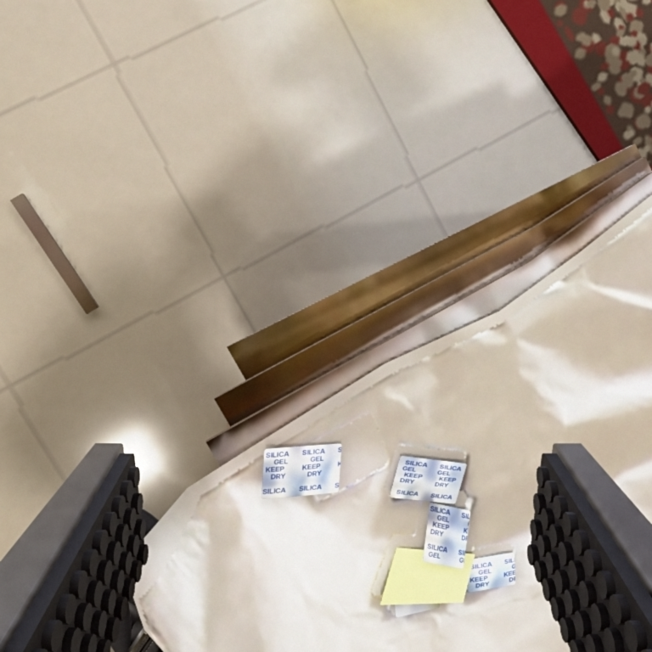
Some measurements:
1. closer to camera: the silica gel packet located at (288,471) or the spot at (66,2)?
the silica gel packet located at (288,471)
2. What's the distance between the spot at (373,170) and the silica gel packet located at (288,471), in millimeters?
623 millimeters
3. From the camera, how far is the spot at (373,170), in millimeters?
902 millimeters
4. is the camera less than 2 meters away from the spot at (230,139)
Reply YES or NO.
YES
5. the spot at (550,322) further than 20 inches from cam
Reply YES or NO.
NO
